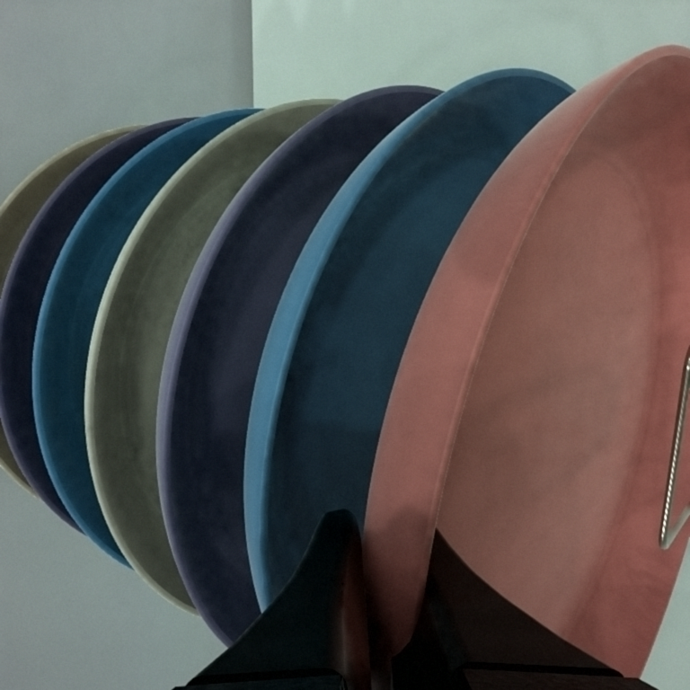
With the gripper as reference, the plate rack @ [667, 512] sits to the right.
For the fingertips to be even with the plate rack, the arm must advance 41 mm.
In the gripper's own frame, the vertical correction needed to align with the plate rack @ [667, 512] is 16 mm down.
